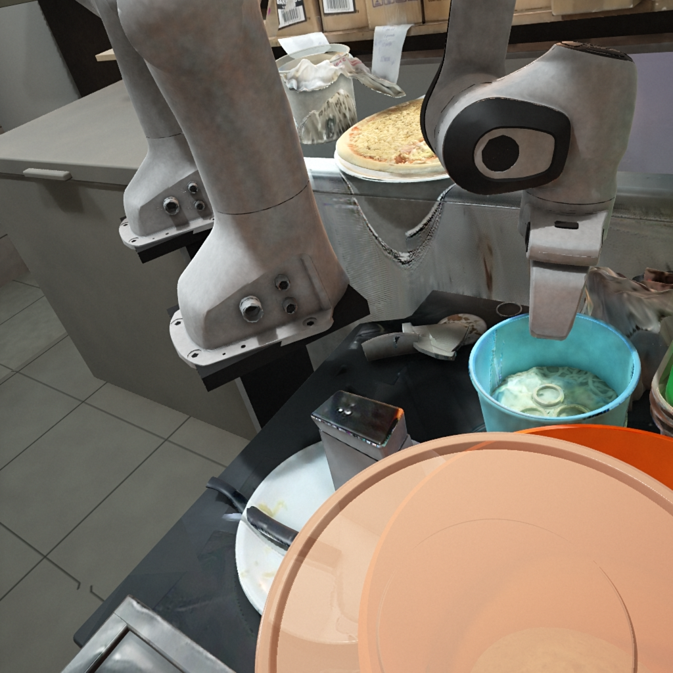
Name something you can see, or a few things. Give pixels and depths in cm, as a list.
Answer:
- black utensil handle (282, 532): 67.2 cm
- bag-lined bucket (325, 75): 107.5 cm

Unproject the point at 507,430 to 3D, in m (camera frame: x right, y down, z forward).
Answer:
(0.173, 0.095, 0.614)

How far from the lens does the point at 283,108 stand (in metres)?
0.581

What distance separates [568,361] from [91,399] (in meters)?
1.905

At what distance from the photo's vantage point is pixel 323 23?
1.247 metres

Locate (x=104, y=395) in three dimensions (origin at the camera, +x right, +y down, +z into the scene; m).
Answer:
(-0.844, 0.214, 2.199)

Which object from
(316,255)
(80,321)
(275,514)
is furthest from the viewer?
(80,321)

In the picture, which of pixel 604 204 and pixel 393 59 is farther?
pixel 393 59

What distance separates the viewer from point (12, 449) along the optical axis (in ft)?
6.775

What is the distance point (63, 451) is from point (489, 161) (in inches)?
73.76

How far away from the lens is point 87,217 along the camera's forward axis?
5.153 ft

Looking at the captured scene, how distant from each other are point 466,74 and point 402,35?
0.595 metres

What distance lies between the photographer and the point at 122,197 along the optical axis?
1416 mm

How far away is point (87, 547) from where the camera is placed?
1659mm

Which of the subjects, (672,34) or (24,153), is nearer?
(672,34)

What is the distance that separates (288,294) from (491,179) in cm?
24.4

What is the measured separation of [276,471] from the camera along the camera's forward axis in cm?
73.8

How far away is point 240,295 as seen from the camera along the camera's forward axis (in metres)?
0.642
